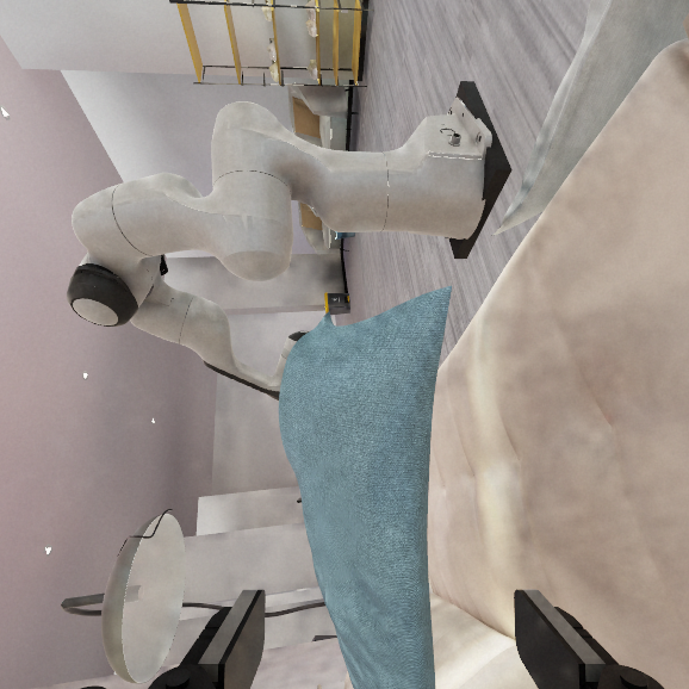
1. What direction, left or right, puts the gripper in line with the spot at pixel (609, 621)? Reply in plain English.
Going by the photo, right.
2. How far in front of the end effector tip, along its axis, is the blue cushion at (371, 572)? Reply in plain English.
15.2 cm forward.
3. I want to know the distance between the gripper fingertips and the spot at pixel (622, 194). Reply in plain English.
I'd put it at 42.7 cm.
4. What's the approach-axis offset to the spot at pixel (609, 621) from the fingertips? Reply in plain English.
Around 28.8 cm forward.
5. From the jaws, how far left or right is the blue cushion at (371, 572)? Reply in plain English.
0.2 cm to the left, approximately.
6. In the tool frame, what's the up-or-down component of the offset to the spot at pixel (609, 621) from the tool axis? Reply in plain English.
Looks like 17.5 cm down.
